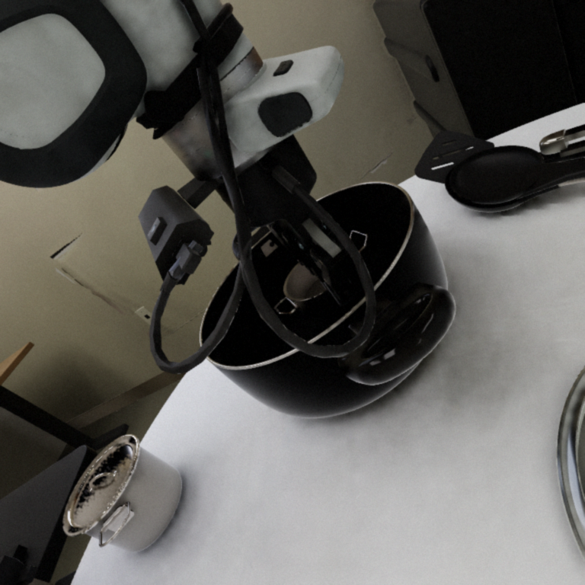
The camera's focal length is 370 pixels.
- So how far is the steel pot lid at pixel x=116, y=468 from the kitchen utensil at pixel x=439, y=177? Round it.
- about 48 centimeters
- How far away from the viewer does the kitchen utensil at pixel x=439, y=177 sit? Round it.
- about 46 centimeters
- Say the depth of point x=312, y=1. Round it.
- about 114 centimeters
- Guess how far the steel pot lid at pixel x=116, y=468 is from the lens. Round it.
- about 37 centimeters
- Point x=116, y=445 from point x=63, y=196, distance? Round it.
- about 152 centimeters
- What's the depth of point x=63, y=196 in this frame? Round it.
- about 158 centimeters
- Point x=525, y=62 vs point x=116, y=445, which is nearer the lens?
- point x=116, y=445
